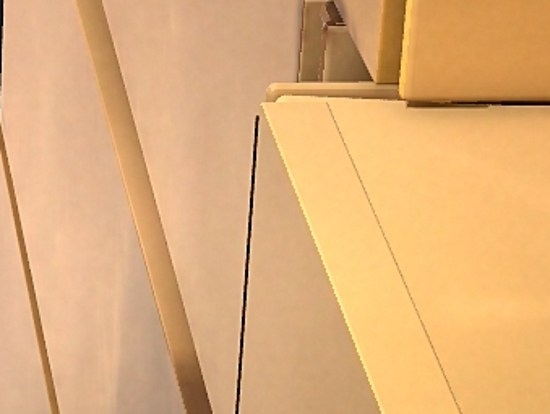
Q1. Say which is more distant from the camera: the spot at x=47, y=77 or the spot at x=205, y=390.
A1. spot at x=47, y=77

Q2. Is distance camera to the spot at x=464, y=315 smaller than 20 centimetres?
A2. Nope

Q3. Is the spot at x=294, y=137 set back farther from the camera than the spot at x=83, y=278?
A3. Nope

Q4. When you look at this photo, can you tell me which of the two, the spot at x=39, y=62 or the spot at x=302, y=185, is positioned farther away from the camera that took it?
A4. spot at x=39, y=62

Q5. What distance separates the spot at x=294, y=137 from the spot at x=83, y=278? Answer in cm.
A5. 18.9

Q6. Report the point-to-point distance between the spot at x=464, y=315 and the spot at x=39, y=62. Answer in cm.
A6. 27.9

